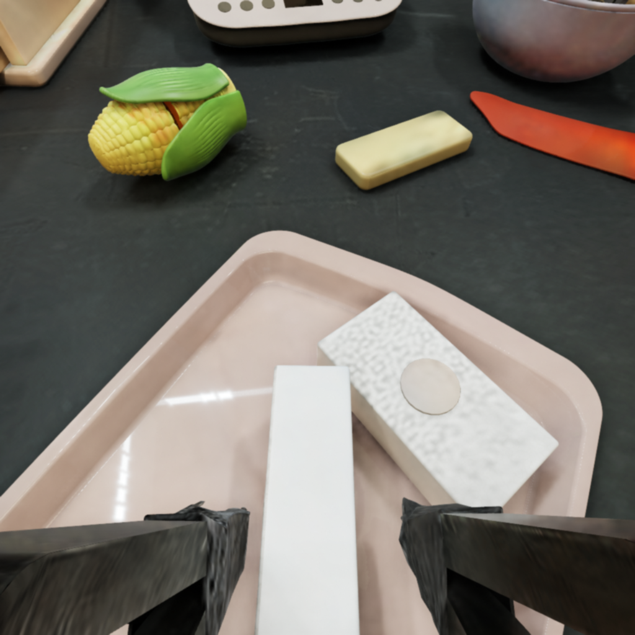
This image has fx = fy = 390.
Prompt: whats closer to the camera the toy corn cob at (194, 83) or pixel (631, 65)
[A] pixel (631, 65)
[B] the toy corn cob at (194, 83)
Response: B

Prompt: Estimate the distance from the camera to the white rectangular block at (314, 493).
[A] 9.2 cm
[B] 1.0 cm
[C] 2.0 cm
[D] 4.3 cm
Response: A

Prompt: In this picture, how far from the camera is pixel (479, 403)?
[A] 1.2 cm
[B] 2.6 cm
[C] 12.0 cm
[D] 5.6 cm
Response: C

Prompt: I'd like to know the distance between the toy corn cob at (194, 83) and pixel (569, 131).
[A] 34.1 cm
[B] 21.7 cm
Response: B

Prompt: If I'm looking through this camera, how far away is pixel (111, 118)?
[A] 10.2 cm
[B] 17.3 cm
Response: B

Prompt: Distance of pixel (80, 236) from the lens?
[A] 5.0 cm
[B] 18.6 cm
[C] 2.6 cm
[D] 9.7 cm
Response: B

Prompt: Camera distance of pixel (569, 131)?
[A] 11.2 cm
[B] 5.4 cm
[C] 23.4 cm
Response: C

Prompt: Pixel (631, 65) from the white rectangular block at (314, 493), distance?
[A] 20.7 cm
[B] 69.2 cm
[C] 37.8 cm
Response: C

